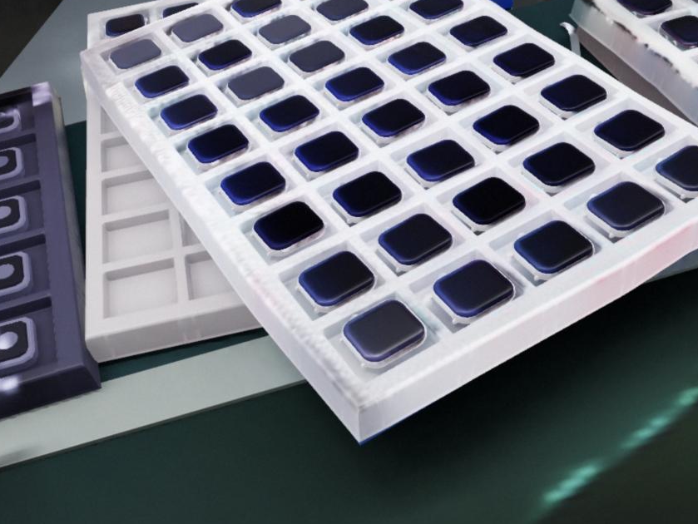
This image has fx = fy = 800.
Given the watch seen at <307, 224> and the spot at pixel <581, 70>, the farther one from the lens is the spot at pixel <581, 70>.
Relative to the camera, the spot at pixel <512, 148> sits at a depth of 59cm.
The depth of the spot at pixel <527, 254> is 51cm.
The distance from the camera to the spot at pixel <349, 450> is 52cm.
Relative to the camera, the spot at pixel <383, 82> sits at a depth of 65cm.
